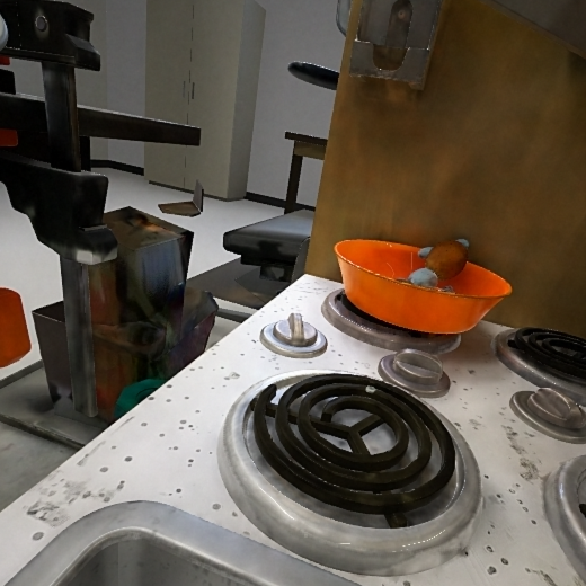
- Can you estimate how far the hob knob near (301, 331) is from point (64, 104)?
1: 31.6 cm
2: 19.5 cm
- 2: 19.5 cm
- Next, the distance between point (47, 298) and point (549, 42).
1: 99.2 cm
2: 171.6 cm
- 2: 171.6 cm
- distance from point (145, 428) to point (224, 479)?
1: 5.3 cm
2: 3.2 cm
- 1: 5.3 cm
